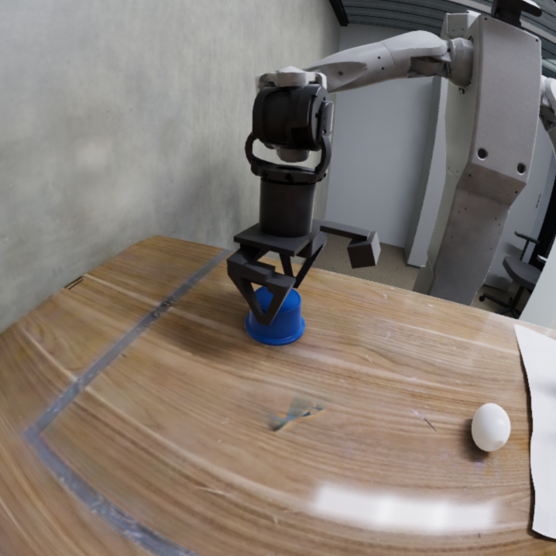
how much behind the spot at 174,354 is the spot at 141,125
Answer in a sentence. Compared with the spot at 174,354, the spot at 141,125 is farther from the lens by 0.18m.
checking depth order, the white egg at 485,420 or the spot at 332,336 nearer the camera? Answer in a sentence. In this photo, of the white egg at 485,420 and the spot at 332,336, the one closer to the camera is the white egg at 485,420.
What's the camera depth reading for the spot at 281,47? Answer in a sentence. From the lens, the spot at 281,47 is about 0.99m away.
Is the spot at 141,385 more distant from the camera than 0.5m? no
